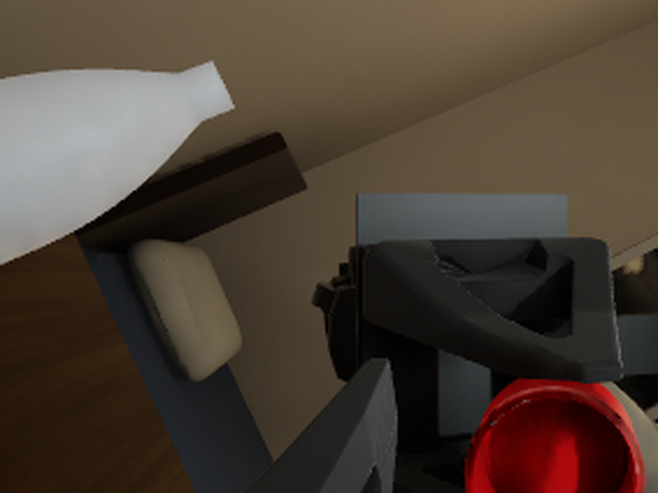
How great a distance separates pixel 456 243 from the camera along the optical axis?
19.9 cm

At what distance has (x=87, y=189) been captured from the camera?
1.198ft

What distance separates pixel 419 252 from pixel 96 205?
222 millimetres

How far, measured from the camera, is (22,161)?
351mm

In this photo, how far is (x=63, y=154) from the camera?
35.5cm

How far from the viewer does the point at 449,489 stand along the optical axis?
170 millimetres

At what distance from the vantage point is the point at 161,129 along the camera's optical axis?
370mm

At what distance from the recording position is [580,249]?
7.56 inches

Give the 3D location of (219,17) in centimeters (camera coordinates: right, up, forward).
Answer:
(-13.1, 30.3, 103.0)

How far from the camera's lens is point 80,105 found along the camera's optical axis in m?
0.357

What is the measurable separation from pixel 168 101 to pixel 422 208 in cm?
18.4

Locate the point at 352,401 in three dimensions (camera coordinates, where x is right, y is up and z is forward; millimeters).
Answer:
(4, -19, 100)
